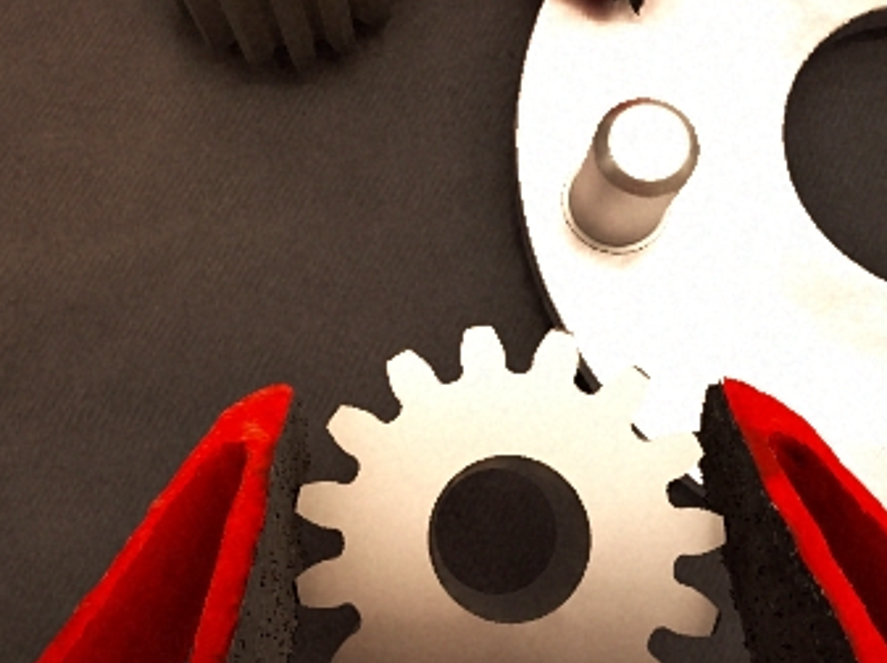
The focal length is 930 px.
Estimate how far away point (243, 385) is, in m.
0.151
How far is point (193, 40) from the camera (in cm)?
16.4
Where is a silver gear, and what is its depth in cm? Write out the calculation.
Location: (585, 590)
Opposite edges: (344, 543), (723, 543)
Apparent size = 723 - 344 = 379 px
Real size ≈ 3.6 cm
Depth = focal length × real size / apparent size = 930 × 3.6 / 379 = 8.8 cm
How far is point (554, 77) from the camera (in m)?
0.153
